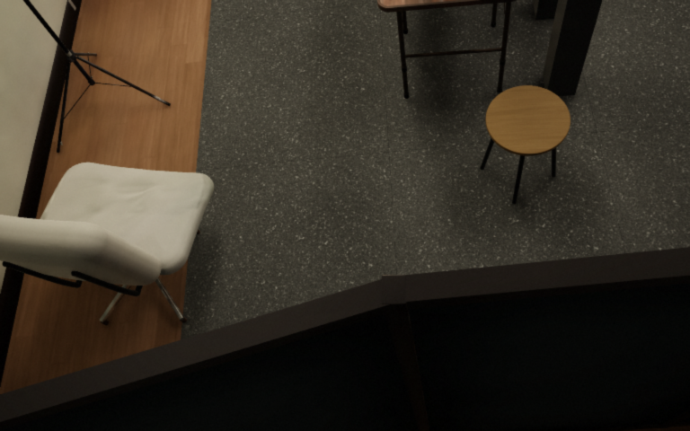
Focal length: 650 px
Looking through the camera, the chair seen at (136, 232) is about 269cm away.
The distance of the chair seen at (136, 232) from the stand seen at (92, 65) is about 112cm.
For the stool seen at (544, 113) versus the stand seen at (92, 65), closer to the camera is the stool.
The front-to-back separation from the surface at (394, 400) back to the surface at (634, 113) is 145cm.
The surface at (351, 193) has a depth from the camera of 314cm.
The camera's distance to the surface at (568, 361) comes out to 143cm.
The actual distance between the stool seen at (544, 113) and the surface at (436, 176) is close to 63cm.
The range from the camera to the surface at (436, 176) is 312cm.
